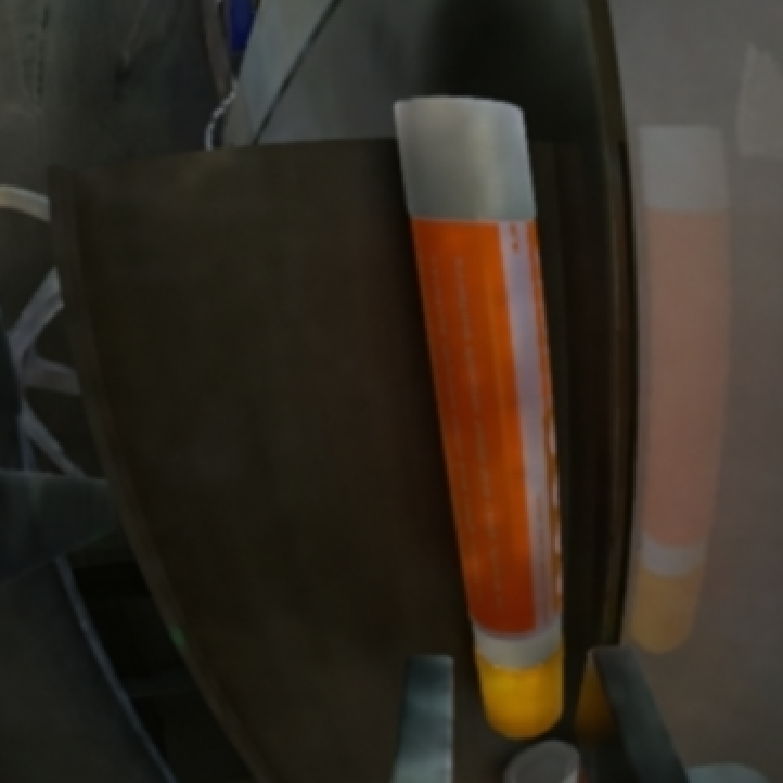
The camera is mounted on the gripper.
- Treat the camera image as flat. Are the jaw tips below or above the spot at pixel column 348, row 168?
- below
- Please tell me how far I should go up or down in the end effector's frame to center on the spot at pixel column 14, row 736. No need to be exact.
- down: 7 inches
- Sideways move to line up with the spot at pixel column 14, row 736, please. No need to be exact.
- left: 10 inches
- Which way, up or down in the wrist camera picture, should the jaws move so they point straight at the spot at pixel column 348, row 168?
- up
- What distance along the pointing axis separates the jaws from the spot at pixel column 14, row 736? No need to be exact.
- 2 inches
